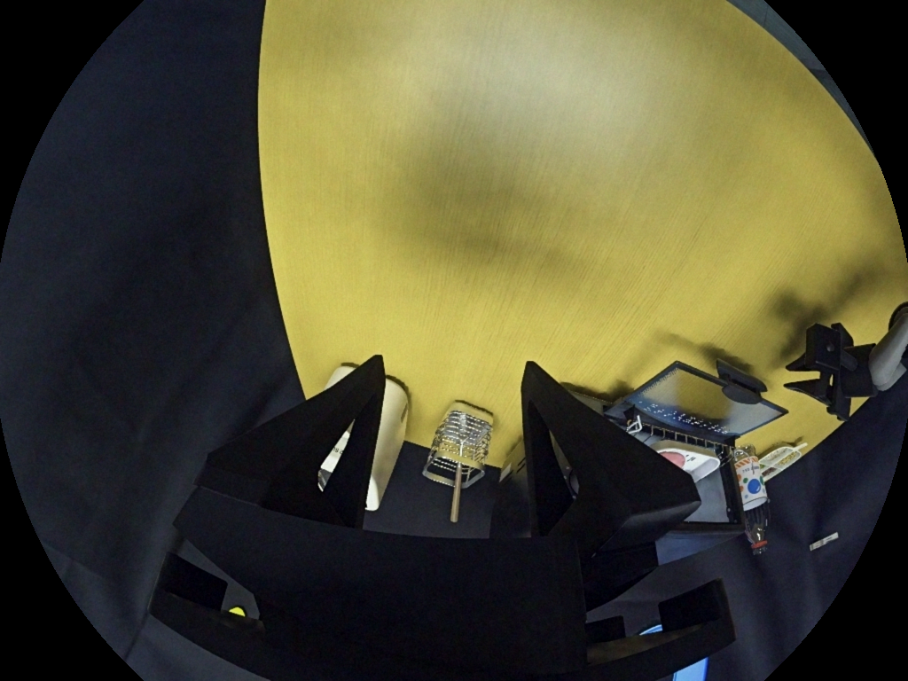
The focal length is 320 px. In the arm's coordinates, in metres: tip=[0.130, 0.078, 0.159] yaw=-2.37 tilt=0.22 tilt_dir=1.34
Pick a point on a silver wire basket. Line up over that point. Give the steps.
Silver wire basket: at (487, 419)
Going straight down, the gripper lands at: (504, 200)
Gap right in the picture ≈ 0.016 m (measured parallel to the ground, though from here the point appears left of the landing spot)
Gap up in the picture ≈ -0.323 m
Picture right, in the arm's axes = (cos(yaw), sin(yaw)) = (cos(-2.37), sin(-2.37)) = (-0.717, -0.697)
Picture up, in the arm's axes = (-sin(yaw), cos(yaw)) = (0.697, -0.717)
Move = gap right * picture right + gap up * picture up = 0.016 * (-0.717, -0.697) + (-0.323) * (0.697, -0.717) = (-0.237, 0.220) m
New position = tip + move = (0.130, 0.078) + (-0.237, 0.220) = (-0.107, 0.298) m
Length of the move = sqrt((-0.237)^2 + 0.220^2) = 0.323 m
Lined up before the move (within 0.02 m)? 0.323 >= 0.02, so no
